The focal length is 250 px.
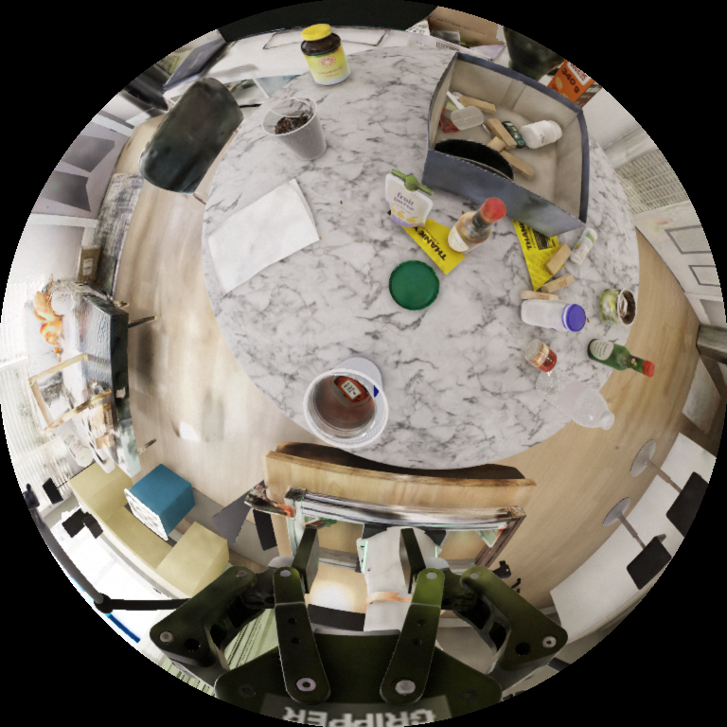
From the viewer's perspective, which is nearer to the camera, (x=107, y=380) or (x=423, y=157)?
(x=423, y=157)

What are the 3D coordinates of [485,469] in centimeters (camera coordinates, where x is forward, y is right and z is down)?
(52.3, 29.4, 25.5)

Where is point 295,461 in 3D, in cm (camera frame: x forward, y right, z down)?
(47.8, -13.9, 20.1)

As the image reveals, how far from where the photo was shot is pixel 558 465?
1244 millimetres

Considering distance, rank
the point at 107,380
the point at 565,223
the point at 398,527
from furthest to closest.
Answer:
the point at 107,380
the point at 398,527
the point at 565,223

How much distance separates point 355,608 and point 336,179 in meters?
1.30

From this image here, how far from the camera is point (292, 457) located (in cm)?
48.9

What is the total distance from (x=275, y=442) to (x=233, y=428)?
31.1 centimetres

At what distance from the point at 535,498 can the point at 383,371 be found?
68.91 inches

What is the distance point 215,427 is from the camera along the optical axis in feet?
4.76

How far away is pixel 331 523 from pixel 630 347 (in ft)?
6.48

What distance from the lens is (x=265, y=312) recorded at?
0.45m

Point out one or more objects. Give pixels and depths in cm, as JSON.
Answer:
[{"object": "white bottle", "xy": [535, 138], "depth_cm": 26.4}, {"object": "white paper", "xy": [263, 226], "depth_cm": 40.9}, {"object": "yellow leaflet", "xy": [445, 261], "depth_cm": 39.0}, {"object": "yellow packet", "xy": [531, 246], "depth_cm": 36.0}]

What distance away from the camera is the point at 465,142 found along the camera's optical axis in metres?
0.29

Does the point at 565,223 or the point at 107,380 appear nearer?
the point at 565,223

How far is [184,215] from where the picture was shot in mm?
1129

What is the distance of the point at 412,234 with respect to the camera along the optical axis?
1.259 feet

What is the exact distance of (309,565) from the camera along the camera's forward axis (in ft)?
0.30
